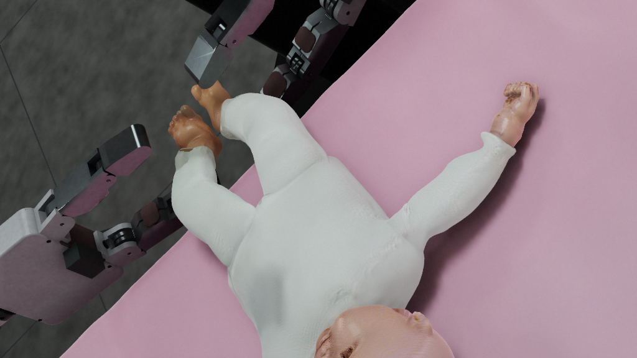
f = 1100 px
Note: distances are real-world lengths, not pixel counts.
As the crow flies, the spot at pixel x=317, y=197 to the spot at pixel x=491, y=323 is 8 in.
In camera coordinates, the baby doll at x=338, y=242 has a depth of 38 in.
The camera sees the spot at pixel x=569, y=276 at a depth of 36 in.
In camera coordinates, the spot at pixel x=499, y=185 has a depth of 39 in.
